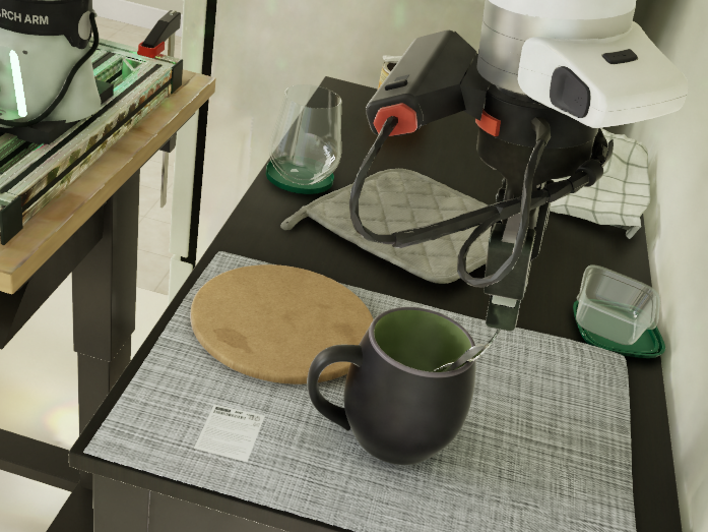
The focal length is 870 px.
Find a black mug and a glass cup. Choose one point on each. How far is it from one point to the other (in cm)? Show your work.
Black mug: pixel (399, 403), depth ~ 67.7 cm
Glass cup: pixel (305, 162), depth ~ 105.0 cm
Gap across the image ~ 28.1 cm
Depth gap = 105.0 - 67.7 = 37.3 cm
Distance = sqrt(gap across the image**2 + depth gap**2) = sqrt(28.1**2 + 37.3**2) = 46.7 cm
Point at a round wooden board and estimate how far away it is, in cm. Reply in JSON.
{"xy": [314, 308], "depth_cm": 87.9}
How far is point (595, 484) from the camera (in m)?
0.76
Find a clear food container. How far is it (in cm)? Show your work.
Location: (617, 296)
Edges: (580, 292), (657, 323)
Size in pixels = sqrt((657 - 580)**2 + (323 - 292)**2) = 83 px
Actual size ~ 8.4 cm
Depth = focal length * actual size / size in pixels = 870 * 8.4 / 83 = 88.0 cm
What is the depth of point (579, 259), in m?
1.06
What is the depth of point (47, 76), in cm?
101.5
